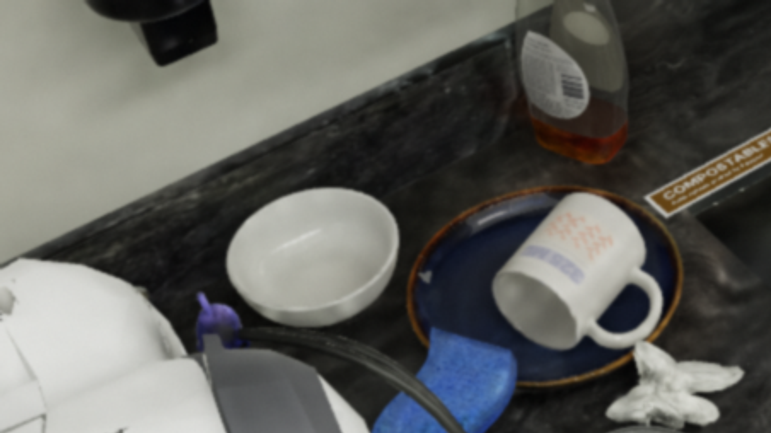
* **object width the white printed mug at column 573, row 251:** 12 centimetres
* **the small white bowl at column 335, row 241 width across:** 14 centimetres
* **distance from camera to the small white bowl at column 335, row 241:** 147 centimetres
